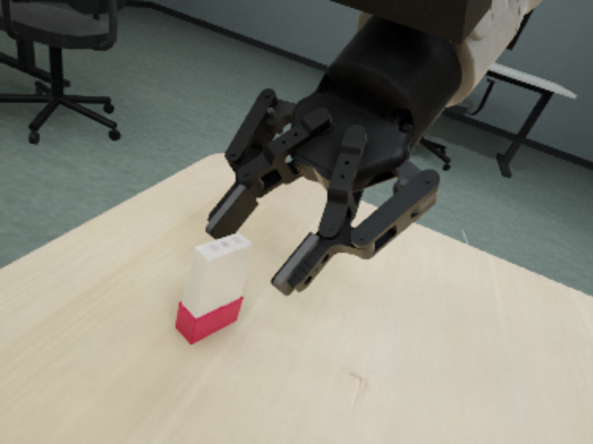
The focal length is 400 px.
### Taking depth into account, what's the distance between the surface at (429, 312) and the surface at (557, 312), in centimeters?
15.6 cm

### Taking depth into account, what's the distance between the surface at (396, 395) and the surface at (421, 308), in centimeters?
10.3 cm

### Taking depth into account, what's the distance between the surface at (343, 386) and the surface at (315, 315), in centimeters?
6.0 cm

